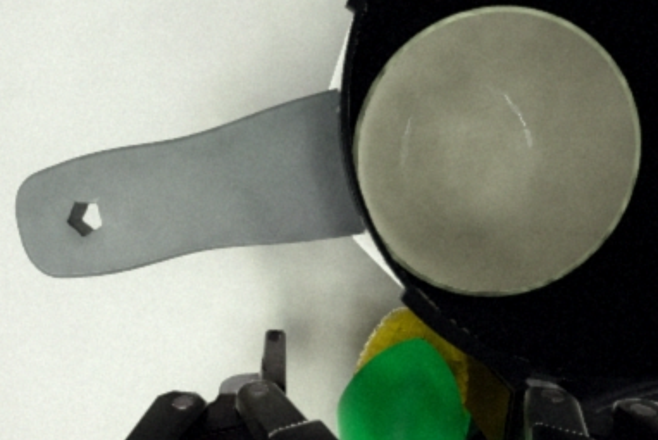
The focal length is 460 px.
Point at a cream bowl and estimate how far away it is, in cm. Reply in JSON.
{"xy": [462, 133], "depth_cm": 16.2}
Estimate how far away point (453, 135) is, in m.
0.16
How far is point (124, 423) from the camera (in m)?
0.18
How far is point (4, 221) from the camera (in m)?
0.17
